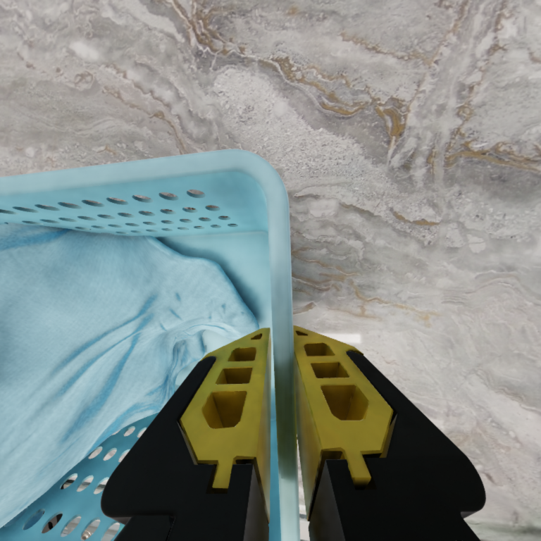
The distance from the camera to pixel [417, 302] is 138 mm.
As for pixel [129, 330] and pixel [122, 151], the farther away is pixel [122, 151].
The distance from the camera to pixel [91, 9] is 150 mm.
